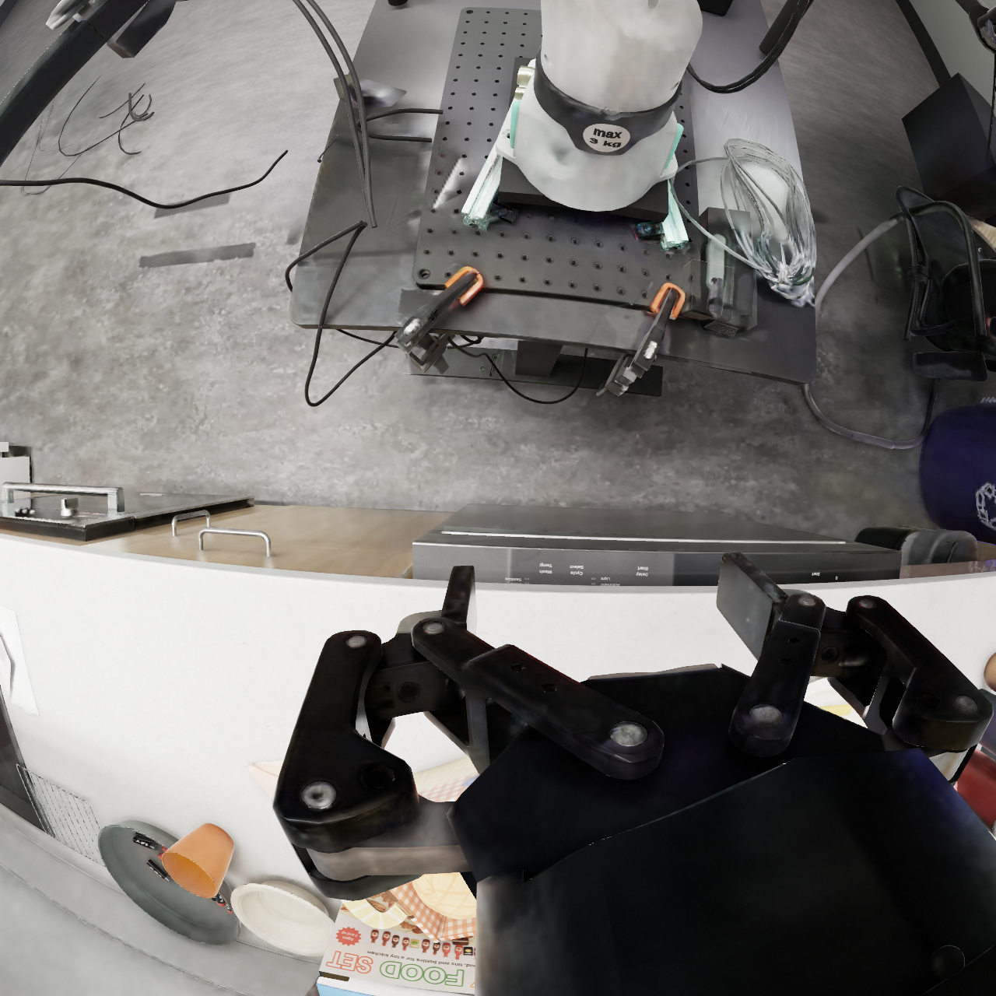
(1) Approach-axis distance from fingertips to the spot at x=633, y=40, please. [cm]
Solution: That'd be 11.0 centimetres.
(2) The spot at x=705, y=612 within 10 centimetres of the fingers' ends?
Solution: No
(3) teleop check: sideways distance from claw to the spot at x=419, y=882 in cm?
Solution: My estimate is 10.5 centimetres to the left.
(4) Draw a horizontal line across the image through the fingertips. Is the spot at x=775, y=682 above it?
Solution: No.
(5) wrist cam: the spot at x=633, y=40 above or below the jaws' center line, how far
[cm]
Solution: Move 28.6 centimetres up.
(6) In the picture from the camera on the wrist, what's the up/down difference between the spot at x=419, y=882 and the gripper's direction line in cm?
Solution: Moving 35.2 centimetres down aligns it.
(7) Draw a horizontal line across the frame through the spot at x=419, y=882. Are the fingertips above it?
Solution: Yes.
